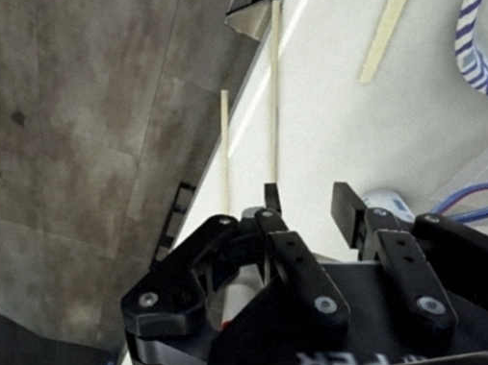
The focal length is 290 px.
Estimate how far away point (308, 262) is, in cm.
8.6
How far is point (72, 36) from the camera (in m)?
1.067
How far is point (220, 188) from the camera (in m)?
0.375
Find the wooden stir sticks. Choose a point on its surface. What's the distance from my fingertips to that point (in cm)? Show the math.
Where the fingertips would meet: at (304, 198), depth: about 17.0 cm
Wooden stir sticks: at (274, 48), depth: about 26.0 cm
Forward = object depth - fingertip depth = 26.0 - 17.0 = 9.0 cm
Right of the fingertips: about -0.6 cm
Down from the fingertips: about -13.3 cm
Total distance = sqrt(forward^2 + right^2 + down^2) = sqrt(9.0^2 + (-0.6)^2 + (-13.3)^2) = 16.1 cm
